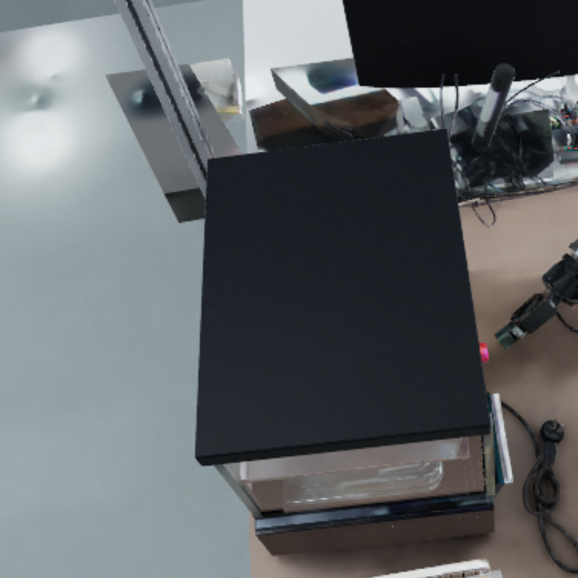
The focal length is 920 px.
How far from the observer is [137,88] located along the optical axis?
195.2 centimetres

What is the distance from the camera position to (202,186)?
170.7 centimetres

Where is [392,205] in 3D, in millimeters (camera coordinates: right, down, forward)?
(144, -116, 1252)

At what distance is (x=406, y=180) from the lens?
126.9 cm

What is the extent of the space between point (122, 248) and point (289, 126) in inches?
41.94

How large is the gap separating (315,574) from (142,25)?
2.875 feet

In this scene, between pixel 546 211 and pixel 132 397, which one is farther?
pixel 132 397

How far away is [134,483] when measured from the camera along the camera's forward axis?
2405 mm

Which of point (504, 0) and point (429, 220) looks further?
point (504, 0)

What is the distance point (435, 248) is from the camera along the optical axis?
3.943ft

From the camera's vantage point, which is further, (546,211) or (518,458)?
(546,211)

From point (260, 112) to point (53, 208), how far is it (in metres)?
1.225

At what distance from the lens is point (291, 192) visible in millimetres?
1297

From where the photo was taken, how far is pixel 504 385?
1537 mm

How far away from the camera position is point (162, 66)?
1449 millimetres

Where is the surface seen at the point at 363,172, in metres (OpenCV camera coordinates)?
(0.106, -0.165, 1.291)

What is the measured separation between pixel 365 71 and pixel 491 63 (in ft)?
0.774
